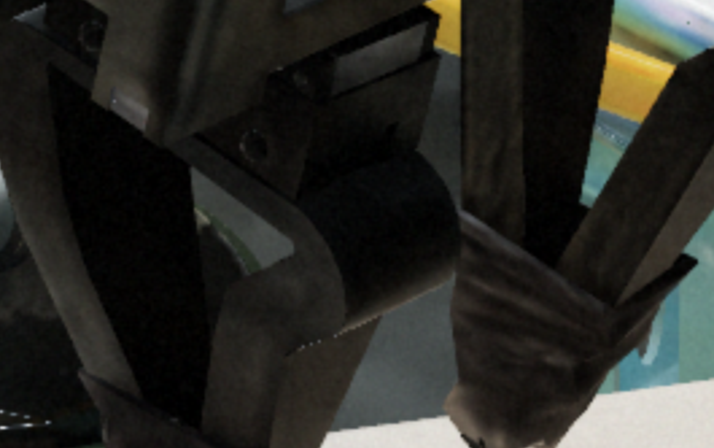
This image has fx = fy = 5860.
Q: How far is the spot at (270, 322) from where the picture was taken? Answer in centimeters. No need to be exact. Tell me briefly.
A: Close to 62 cm.
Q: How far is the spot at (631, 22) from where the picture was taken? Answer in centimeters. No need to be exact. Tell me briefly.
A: Close to 86 cm.
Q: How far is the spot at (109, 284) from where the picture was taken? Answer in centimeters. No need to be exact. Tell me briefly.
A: Close to 64 cm.
